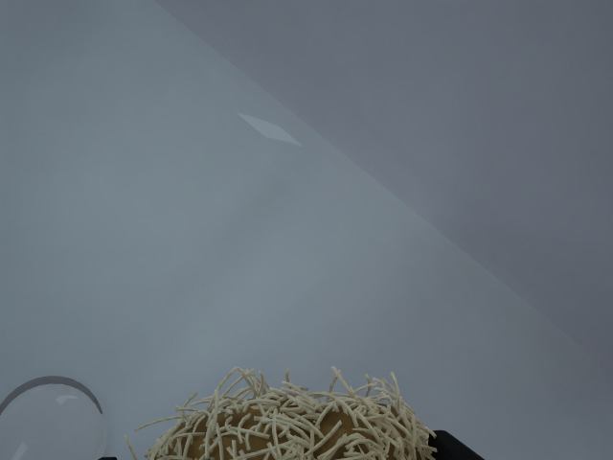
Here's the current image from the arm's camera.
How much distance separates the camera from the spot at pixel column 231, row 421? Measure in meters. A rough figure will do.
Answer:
0.09 metres.
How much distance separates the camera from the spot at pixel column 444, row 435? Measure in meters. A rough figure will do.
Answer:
0.10 metres.
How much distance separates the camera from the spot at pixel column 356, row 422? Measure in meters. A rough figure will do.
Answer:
0.09 metres.
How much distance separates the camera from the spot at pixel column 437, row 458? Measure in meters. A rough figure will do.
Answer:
0.10 metres.
